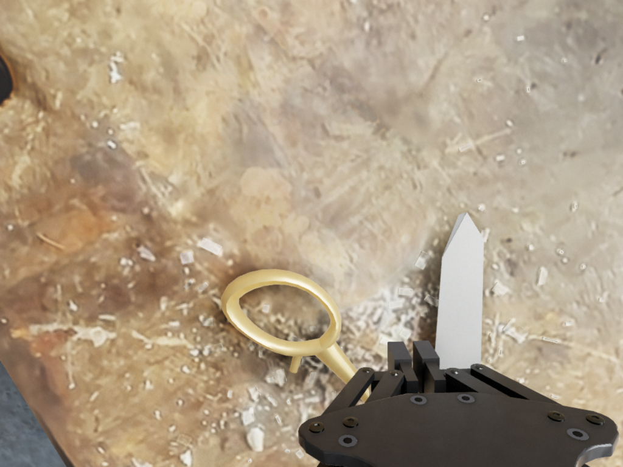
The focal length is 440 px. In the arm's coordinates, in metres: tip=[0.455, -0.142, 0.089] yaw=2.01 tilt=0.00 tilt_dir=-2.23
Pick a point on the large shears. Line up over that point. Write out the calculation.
Large shears: at (463, 298)
Going straight down, the gripper lands at: (398, 338)
Error right in the image ≈ 0.028 m
Error up in the image ≈ 0.023 m
Image right, in the arm's axes = (cos(yaw), sin(yaw)) = (cos(2.01), sin(2.01)) = (-0.425, 0.905)
Image up, in the arm's axes = (-sin(yaw), cos(yaw)) = (-0.905, -0.425)
Move = error right * image right + error up * image up = 0.028 * (-0.425, 0.905) + 0.023 * (-0.905, -0.425) = (-0.033, 0.016) m
Goal = tip + move = (0.455, -0.142) + (-0.033, 0.016) = (0.422, -0.126) m
Distance to move = sqrt((-0.033)^2 + 0.016^2) = 0.037 m
Lined up already (within 0.02 m)? 0.037 >= 0.02, so no
